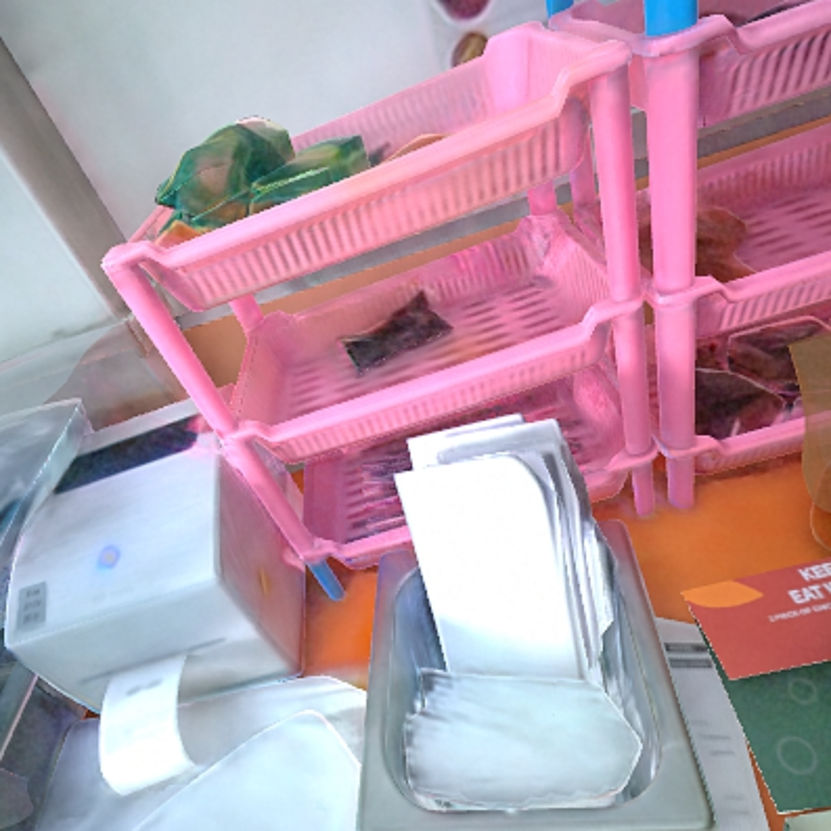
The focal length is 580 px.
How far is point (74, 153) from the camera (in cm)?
56.8
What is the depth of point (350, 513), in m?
0.575
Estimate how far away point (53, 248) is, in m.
0.522
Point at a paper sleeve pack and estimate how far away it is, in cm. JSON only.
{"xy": [582, 572], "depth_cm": 34.4}
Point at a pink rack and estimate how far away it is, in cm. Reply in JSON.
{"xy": [524, 327], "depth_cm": 47.1}
